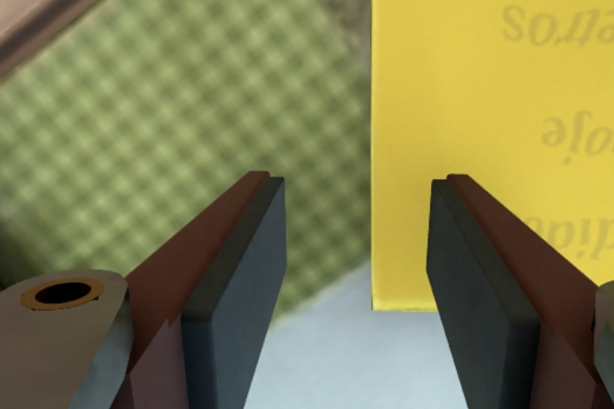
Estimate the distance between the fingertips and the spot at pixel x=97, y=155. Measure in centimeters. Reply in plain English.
Straight-line range from the fingertips to the spot at pixel x=97, y=155: 5.8 centimeters.
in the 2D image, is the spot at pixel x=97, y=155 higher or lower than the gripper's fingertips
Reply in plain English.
In the 2D image, the spot at pixel x=97, y=155 appears higher than the gripper's fingertips.
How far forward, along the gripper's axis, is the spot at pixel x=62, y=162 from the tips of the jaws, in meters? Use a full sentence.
The forward distance from the fingertips along the tool axis to the spot at pixel x=62, y=162 is 0.013 meters.
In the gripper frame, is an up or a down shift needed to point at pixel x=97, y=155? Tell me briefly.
Shift up.
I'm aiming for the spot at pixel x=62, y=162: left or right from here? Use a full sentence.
To reach the spot at pixel x=62, y=162, the hand has to go left.
